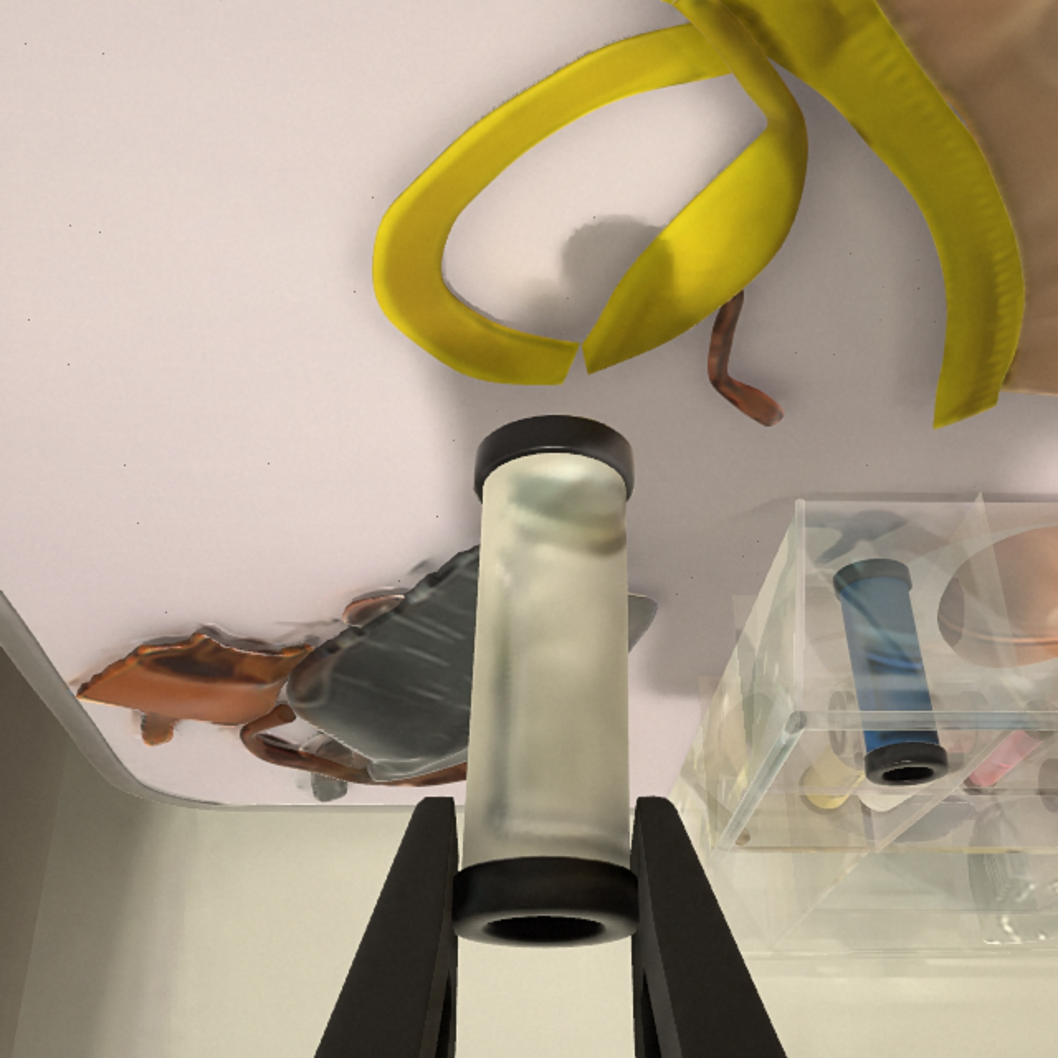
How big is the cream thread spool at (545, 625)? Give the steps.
True span: about 5.6 cm
Edge pixels: (545, 415), (545, 948)
Span in pixels = 948 - 415 = 533 px
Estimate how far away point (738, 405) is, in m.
0.236
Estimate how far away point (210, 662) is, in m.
0.340
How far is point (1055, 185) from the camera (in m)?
0.185
